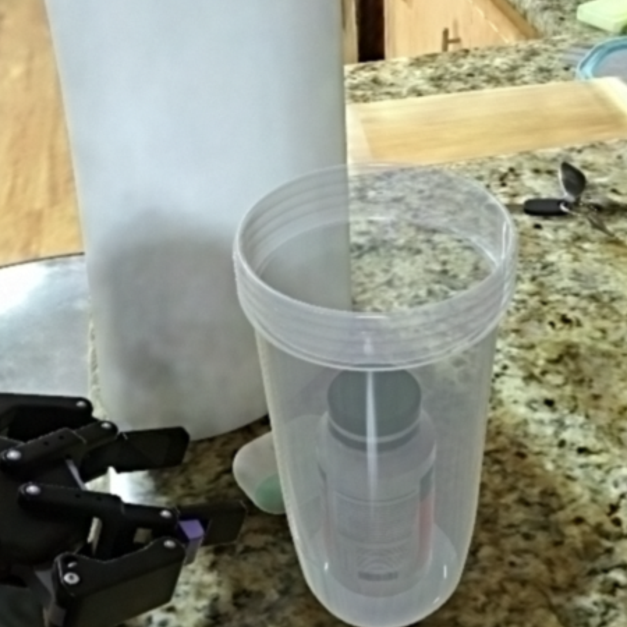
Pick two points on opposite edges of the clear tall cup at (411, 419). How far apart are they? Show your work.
Physical size ≈ 18.8 cm
Edges: (355, 163), (450, 594)
Size in the image = sqrt((450 - 355)^2 + (594 - 163)^2) = 441 px
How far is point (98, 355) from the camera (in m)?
0.52
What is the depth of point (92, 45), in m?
0.41
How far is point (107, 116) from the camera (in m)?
0.42
